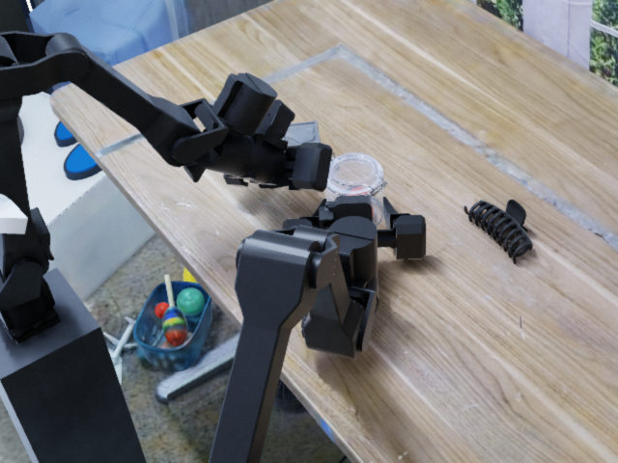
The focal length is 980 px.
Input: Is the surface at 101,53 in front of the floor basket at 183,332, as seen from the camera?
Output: no
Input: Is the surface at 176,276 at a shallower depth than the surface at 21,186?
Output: no
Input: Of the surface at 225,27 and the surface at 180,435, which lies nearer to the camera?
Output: That would be the surface at 225,27.
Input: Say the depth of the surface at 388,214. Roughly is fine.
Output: Looks like 131 cm.
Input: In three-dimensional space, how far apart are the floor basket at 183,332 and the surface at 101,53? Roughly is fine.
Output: I get 83 cm.
